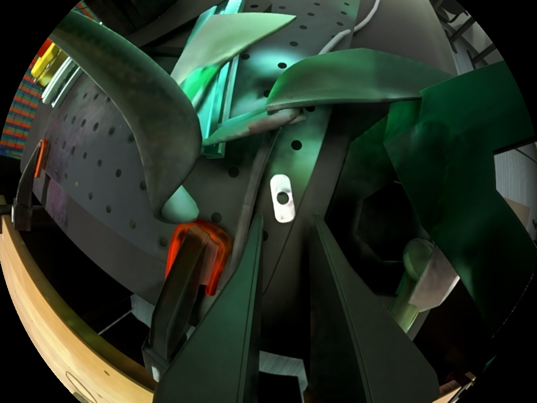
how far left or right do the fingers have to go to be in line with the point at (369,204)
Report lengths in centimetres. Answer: Right: 5.6 cm.
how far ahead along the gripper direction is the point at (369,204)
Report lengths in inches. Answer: 1.0 in.
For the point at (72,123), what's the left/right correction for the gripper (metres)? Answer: Left: 0.192 m.
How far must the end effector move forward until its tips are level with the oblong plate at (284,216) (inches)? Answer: 0.4 in.
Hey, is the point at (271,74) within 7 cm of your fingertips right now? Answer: No.
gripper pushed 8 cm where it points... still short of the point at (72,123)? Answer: No.
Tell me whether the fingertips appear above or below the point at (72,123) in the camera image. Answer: Below.
